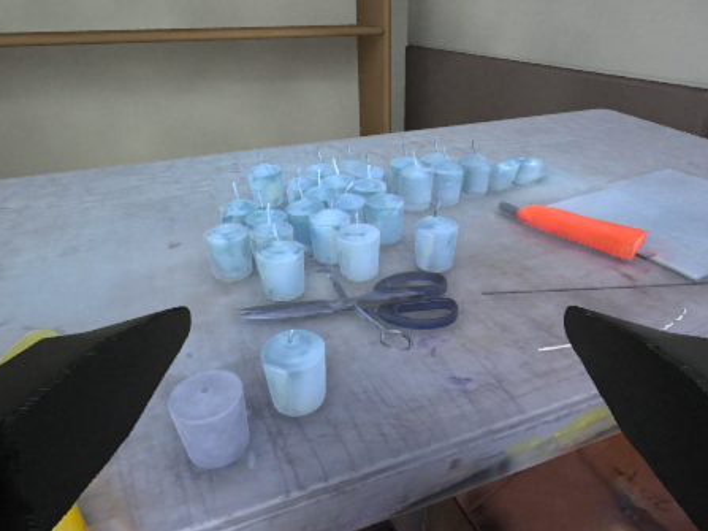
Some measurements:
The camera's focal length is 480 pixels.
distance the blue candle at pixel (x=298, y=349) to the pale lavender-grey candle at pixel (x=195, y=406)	6.2 cm
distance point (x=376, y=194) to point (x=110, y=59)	149.2 cm
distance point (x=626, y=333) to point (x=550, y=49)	121.7 cm
